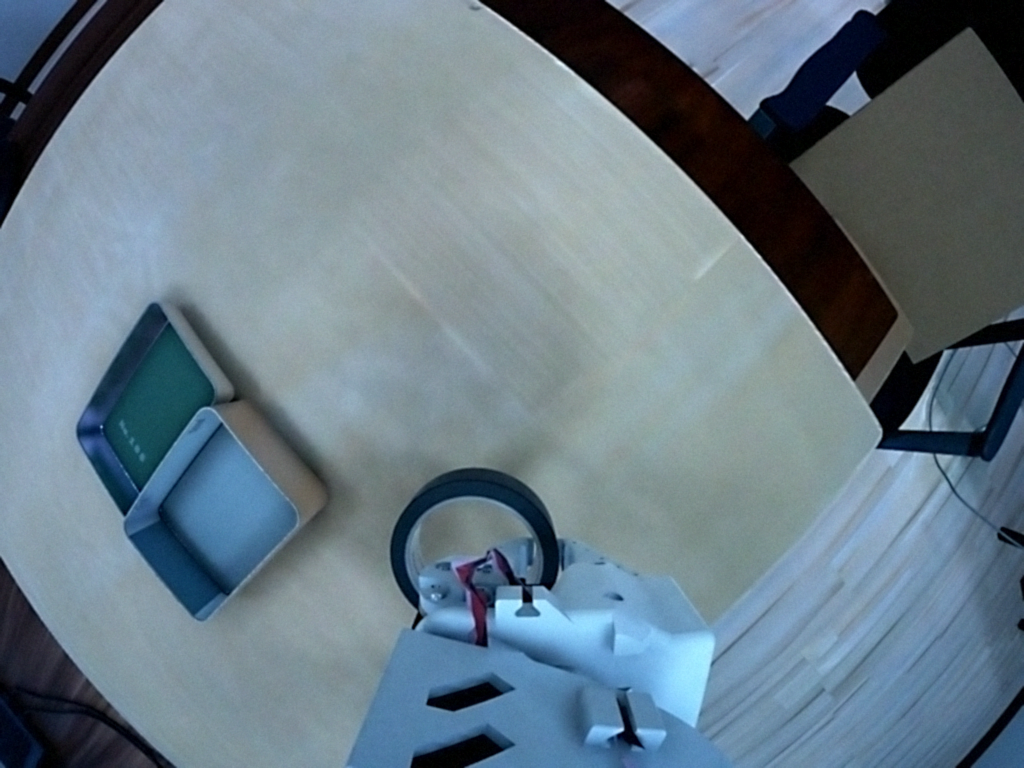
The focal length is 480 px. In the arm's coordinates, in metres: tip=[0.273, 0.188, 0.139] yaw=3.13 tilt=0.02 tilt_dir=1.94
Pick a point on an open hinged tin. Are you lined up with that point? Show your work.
Open hinged tin: at (197, 469)
Spot straight below the gripper: (513, 502)
Error right in the picture ≈ -0.185 m
Error up in the picture ≈ 0.011 m
Picture right, in the arm's axes = (cos(yaw), sin(yaw)) = (cos(3.13), sin(3.13)) = (-1.000, 0.012)
Picture up, in the arm's axes = (-sin(yaw), cos(yaw)) = (-0.012, -1.000)
Move = error right × picture right + error up × picture up = -0.185 × (-1.000, 0.012) + 0.011 × (-0.012, -1.000) = (0.185, -0.013) m
Goal = tip + move = (0.273, 0.188) + (0.185, -0.013) = (0.458, 0.175) m
Distance to move = √(0.185² + (-0.013)²) = 0.185 m
Lined up (within 0.02 m)? 0.185 ≥ 0.02, so no
